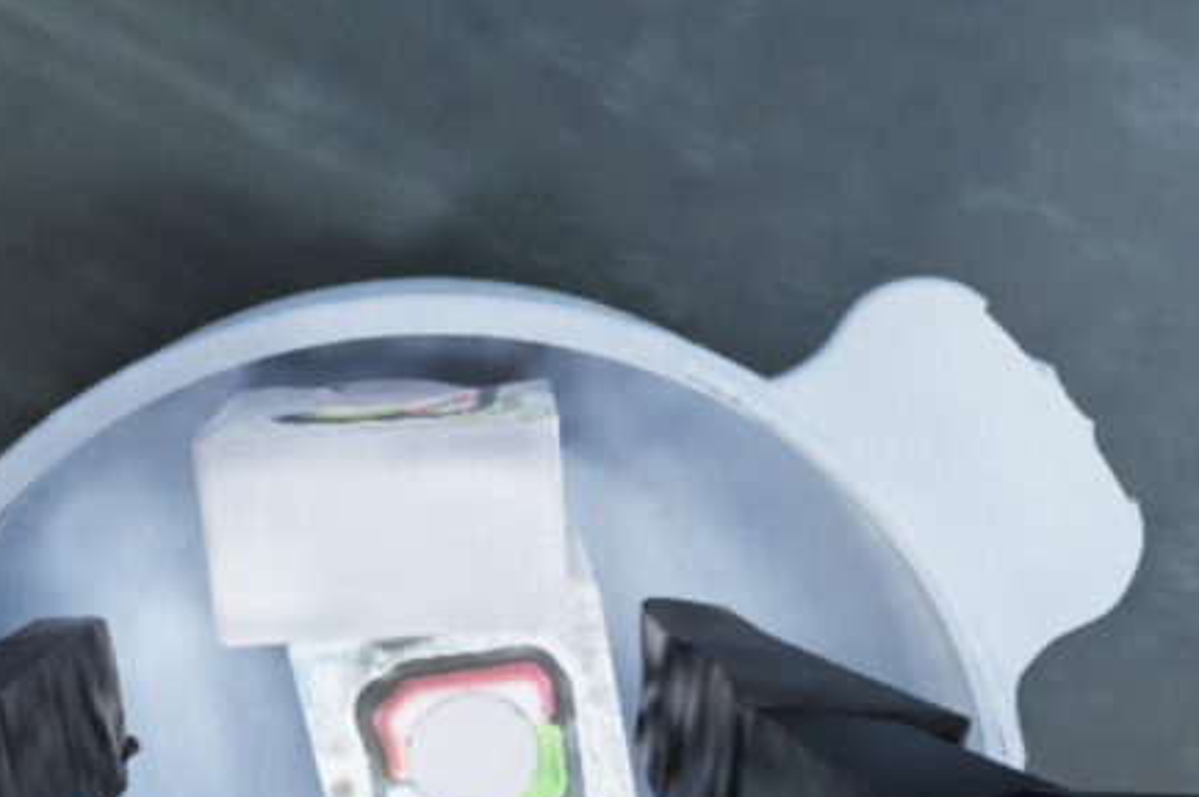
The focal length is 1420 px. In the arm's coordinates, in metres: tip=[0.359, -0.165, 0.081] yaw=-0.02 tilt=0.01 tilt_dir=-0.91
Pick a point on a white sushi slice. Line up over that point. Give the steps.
White sushi slice: at (402, 543)
Spot straight below the gripper: (384, 627)
Gap right in the picture ~ 0.002 m
Gap up in the picture ~ 0.008 m
Picture right, in the arm's axes = (cos(yaw), sin(yaw)) = (cos(-0.02), sin(-0.02)) = (1.000, -0.020)
Picture up, in the arm's axes = (-sin(yaw), cos(yaw)) = (0.020, 1.000)
Move = gap right * picture right + gap up * picture up = 0.002 * (1.000, -0.020) + 0.008 * (0.020, 1.000) = (0.002, 0.008) m
Target = tip + move = (0.359, -0.165) + (0.002, 0.008) = (0.361, -0.157) m
Distance to move = sqrt(0.002**2 + 0.008**2) = 0.008 m
Already lined up (within 0.02 m)? 0.008 < 0.02, so yes
